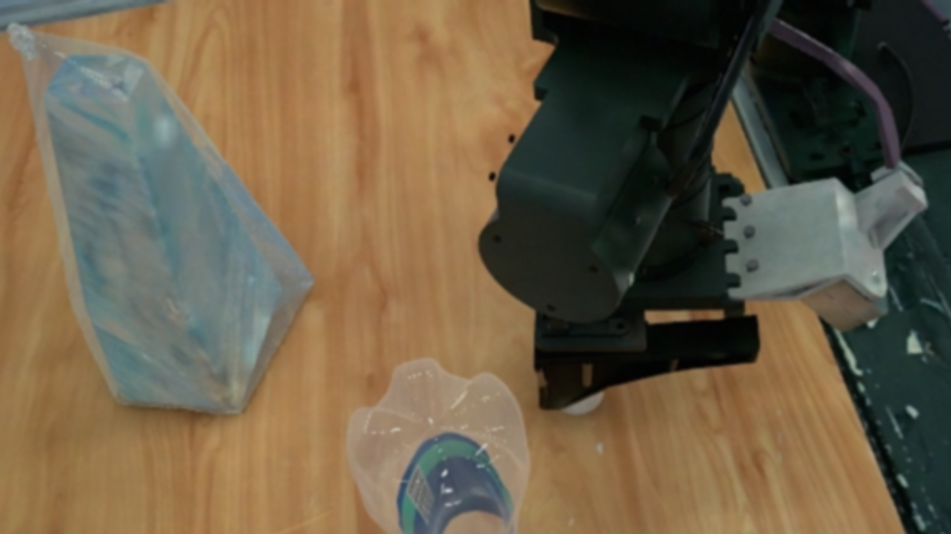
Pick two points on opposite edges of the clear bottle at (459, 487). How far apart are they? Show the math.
Physical size ~ 5.5 cm
Opposite edges: (365, 508), (528, 472)
Size in the image = sqrt((528 - 365)**2 + (508 - 472)**2) = 167 px
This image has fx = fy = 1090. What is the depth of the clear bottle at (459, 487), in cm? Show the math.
Distance from the camera = focal length * physical size / size in the image = 1090 * 5.5 / 167 = 35.9 cm
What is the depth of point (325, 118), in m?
0.79
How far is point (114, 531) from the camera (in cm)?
60.3
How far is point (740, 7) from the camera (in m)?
0.37
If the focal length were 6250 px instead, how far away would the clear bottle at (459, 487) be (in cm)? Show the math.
Distance from the camera = focal length * physical size / size in the image = 6250 * 5.5 / 167 = 205.8 cm
